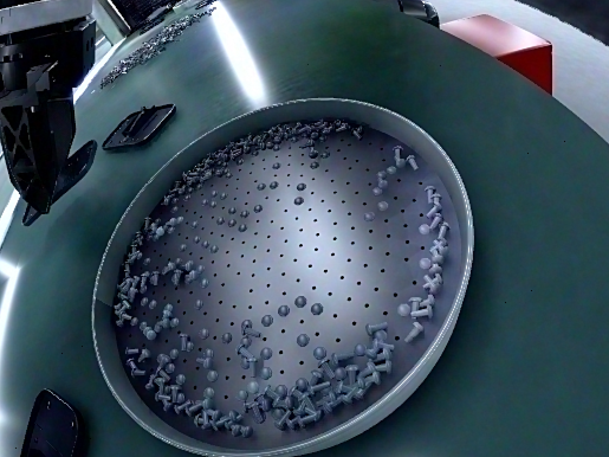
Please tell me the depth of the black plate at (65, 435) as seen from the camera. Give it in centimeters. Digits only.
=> 8.1
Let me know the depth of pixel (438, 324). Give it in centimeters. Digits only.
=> 6.6
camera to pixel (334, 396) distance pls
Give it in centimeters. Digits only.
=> 6.1
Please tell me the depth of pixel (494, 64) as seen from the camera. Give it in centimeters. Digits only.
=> 13.1
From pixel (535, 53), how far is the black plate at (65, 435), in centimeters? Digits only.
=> 101.0
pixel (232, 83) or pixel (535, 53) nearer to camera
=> pixel (232, 83)
